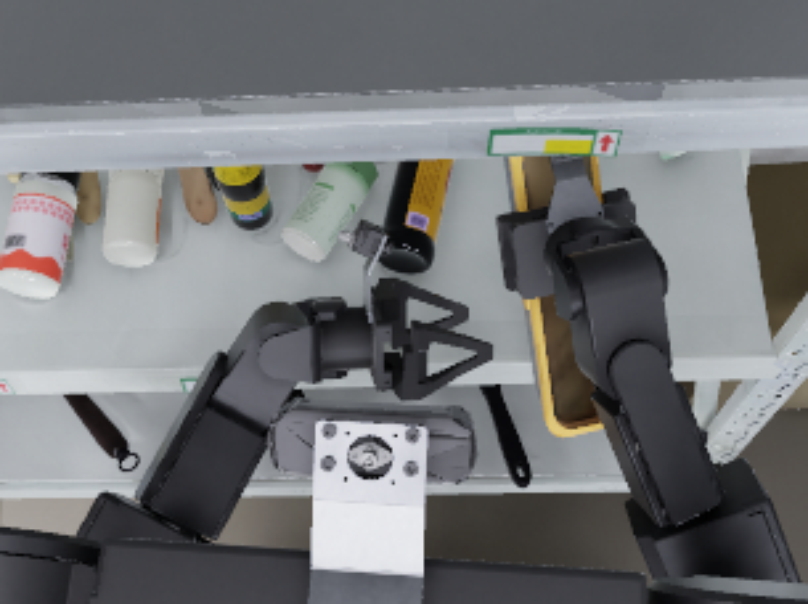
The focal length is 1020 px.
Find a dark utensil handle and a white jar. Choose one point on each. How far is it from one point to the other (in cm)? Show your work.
Dark utensil handle: pixel (96, 427), depth ≈ 136.5 cm
White jar: pixel (30, 274), depth ≈ 104.0 cm
Offset in the image plane ≈ 17.2 cm
Depth offset = 136.5 - 104.0 = 32.5 cm
Straight-line distance = √(offset in the image plane² + depth offset²) = √(17.2² + 32.5²) = 36.8 cm
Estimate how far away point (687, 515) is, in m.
0.774
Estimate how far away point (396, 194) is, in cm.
106.0
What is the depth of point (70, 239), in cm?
111.3
